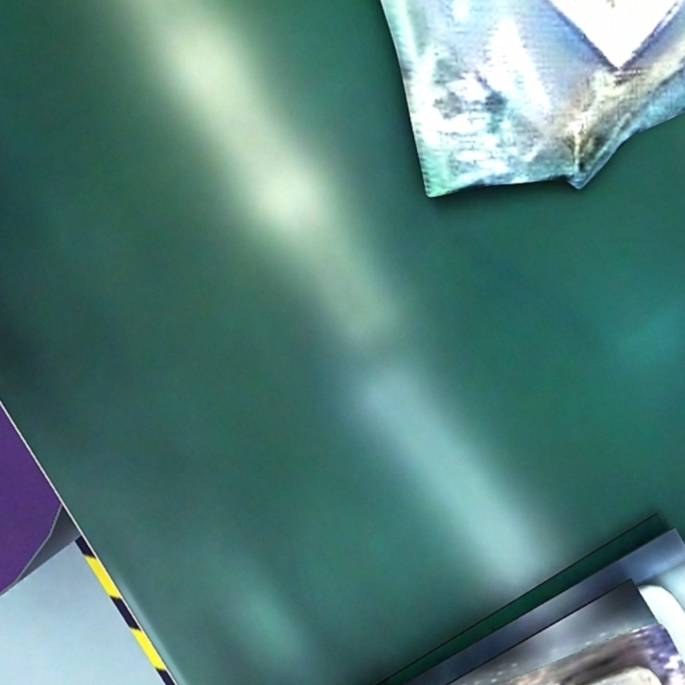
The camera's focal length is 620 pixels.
In this picture, how far from the camera is the point at (x=244, y=178), in metres? -> 0.233
In the actual world, the point at (x=514, y=662) is how far from the point at (x=209, y=312), in metres? -> 0.169
Check: the point at (x=375, y=196) nearer than 0.3 meters to camera? Yes or no? -> Yes.
The point at (x=514, y=662) or the point at (x=127, y=643): which one is farther away from the camera? -> point at (x=127, y=643)
the depth at the point at (x=480, y=318), in metres? -> 0.230
Measure how far the point at (x=375, y=196) and the point at (x=127, y=643) are from each other. Use metres. -> 1.078
